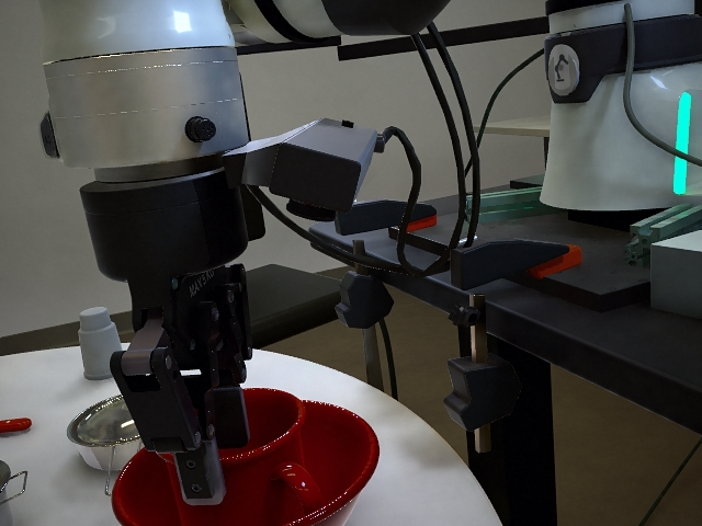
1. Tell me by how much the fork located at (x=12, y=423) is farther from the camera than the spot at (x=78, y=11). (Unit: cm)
34.4
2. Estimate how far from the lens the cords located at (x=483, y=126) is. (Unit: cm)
68.0
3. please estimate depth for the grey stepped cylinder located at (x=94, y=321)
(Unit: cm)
71.6
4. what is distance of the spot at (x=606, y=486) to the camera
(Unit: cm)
161.3
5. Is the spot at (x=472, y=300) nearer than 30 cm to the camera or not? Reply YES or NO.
NO
